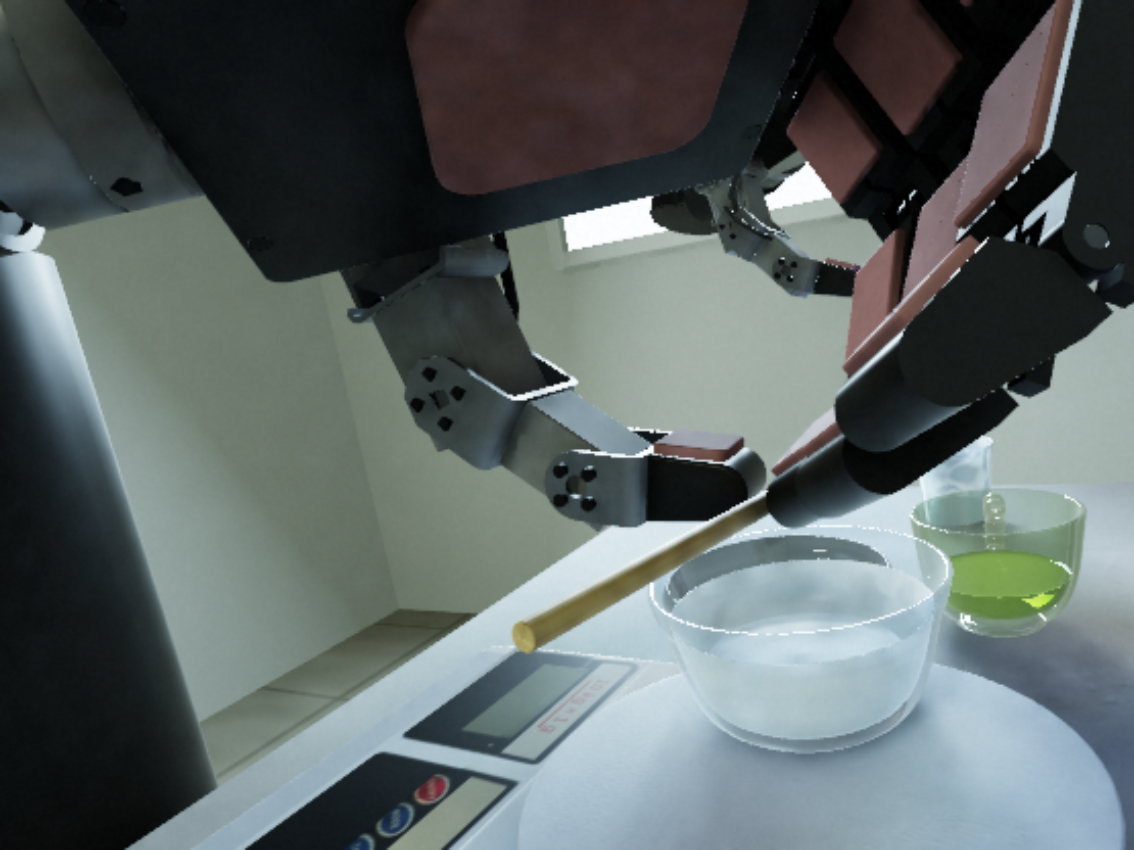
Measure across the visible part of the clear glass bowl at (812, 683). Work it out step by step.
Real size ≈ 6.7 cm
Edges: (666, 638), (937, 638)
Size in the image = 937 - 666 = 271 px
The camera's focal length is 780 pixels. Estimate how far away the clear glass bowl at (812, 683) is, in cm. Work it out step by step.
Depth = focal length · real size / size in the image = 780 · 6.7 / 271 = 19.3 cm
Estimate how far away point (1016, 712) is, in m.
0.204
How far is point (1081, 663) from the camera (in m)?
0.295
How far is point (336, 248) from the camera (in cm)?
19.0
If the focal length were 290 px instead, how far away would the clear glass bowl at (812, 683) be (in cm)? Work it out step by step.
Depth = focal length · real size / size in the image = 290 · 6.7 / 271 = 7.2 cm
